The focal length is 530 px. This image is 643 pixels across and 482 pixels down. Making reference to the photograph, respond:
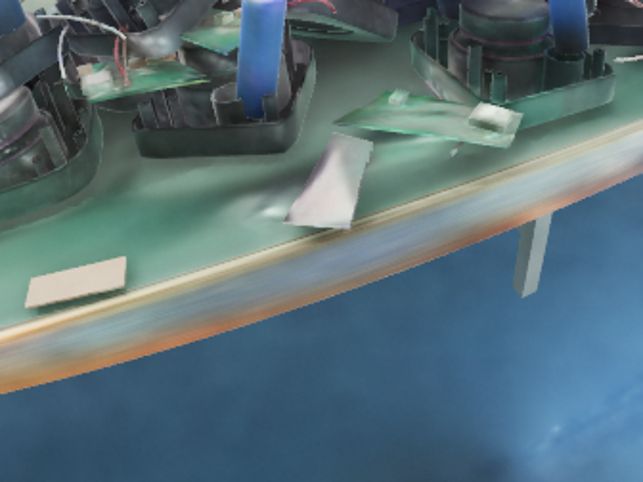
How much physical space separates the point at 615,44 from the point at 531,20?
0.120 m

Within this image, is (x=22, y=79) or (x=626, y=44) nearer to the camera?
(x=22, y=79)

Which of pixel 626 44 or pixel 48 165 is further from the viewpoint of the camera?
pixel 626 44

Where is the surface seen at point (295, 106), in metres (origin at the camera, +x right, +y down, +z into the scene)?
(-0.013, -0.067, 0.258)

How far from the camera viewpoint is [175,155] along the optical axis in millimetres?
267

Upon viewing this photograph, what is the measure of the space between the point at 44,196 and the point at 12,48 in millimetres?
84

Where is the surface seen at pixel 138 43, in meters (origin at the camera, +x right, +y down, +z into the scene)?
(-0.094, -0.097, 0.244)

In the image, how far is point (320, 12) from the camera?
25.2 centimetres

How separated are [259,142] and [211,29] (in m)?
0.064

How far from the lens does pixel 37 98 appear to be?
0.319 metres

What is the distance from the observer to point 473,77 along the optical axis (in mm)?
254

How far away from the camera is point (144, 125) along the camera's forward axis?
10.46 inches

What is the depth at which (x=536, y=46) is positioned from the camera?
0.840 feet

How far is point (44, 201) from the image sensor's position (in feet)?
0.817

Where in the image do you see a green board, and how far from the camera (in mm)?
(467, 127), 221 mm

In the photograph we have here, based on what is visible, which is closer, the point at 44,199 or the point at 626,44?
the point at 44,199

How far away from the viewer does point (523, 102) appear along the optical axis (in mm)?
237

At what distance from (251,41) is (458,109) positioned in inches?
3.89
